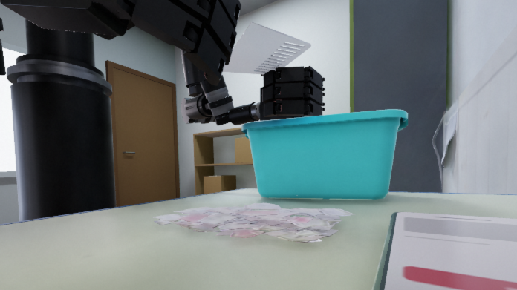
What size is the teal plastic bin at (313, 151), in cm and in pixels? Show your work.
Physical size ≈ 17.9 cm
Edge pixels: (253, 165), (394, 153)
Apparent size = √((394 - 253)² + (165 - 153)²) = 142 px
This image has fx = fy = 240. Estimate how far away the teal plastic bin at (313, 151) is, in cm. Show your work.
Depth = focal length × physical size / apparent size = 240 × 17.9 / 142 = 30.3 cm
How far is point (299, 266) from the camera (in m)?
0.110
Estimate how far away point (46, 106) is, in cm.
45.2
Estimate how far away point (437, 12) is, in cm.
104.4
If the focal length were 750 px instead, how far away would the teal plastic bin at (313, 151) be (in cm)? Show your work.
Depth = focal length × physical size / apparent size = 750 × 17.9 / 142 = 94.5 cm
